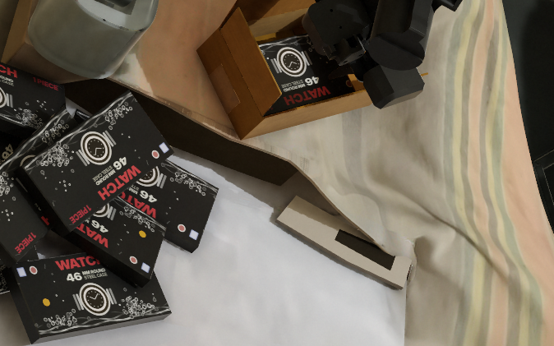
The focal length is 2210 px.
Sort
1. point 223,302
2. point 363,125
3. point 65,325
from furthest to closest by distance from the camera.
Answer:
point 363,125, point 223,302, point 65,325

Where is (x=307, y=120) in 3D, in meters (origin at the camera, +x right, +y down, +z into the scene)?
(0.033, -0.058, 2.447)

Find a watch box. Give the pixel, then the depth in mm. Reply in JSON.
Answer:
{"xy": [91, 167], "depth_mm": 2274}

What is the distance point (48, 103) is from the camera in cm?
233.4

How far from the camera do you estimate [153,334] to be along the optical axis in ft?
7.627

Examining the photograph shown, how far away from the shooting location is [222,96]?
240.3 cm

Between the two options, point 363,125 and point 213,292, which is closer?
point 213,292

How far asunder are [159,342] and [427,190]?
0.381m

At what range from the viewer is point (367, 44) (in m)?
2.293

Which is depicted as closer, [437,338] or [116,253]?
[116,253]

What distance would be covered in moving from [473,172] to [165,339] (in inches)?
17.55

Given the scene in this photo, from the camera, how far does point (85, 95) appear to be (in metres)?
2.396

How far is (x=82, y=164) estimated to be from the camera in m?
2.268

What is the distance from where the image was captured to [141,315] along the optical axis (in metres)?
2.299

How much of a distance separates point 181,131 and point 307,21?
0.782 ft

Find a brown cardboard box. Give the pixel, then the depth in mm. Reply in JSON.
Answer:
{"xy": [247, 71], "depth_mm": 2355}

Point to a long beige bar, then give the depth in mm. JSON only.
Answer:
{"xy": [367, 260], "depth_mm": 2470}

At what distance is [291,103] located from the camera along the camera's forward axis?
2.430 m

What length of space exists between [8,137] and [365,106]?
42.9cm

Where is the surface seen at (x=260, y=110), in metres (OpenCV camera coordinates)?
(-0.018, -0.067, 2.358)
